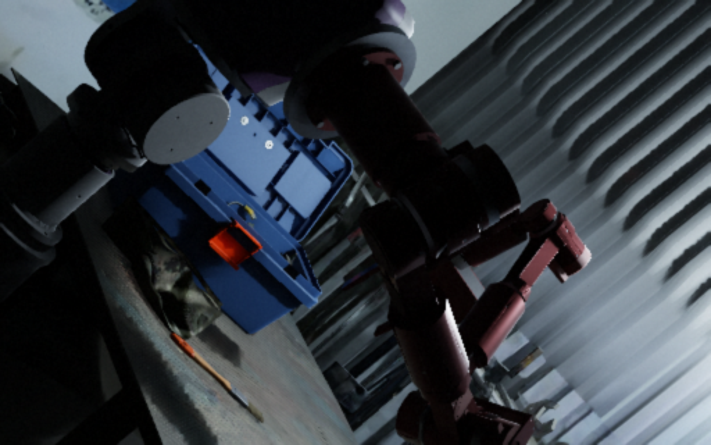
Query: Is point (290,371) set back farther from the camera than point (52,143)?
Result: Yep.
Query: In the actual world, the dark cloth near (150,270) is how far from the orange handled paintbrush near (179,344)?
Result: About 0.12 meters.
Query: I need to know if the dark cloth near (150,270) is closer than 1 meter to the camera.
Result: Nope.
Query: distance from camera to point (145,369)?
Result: Roughly 2.50 meters.
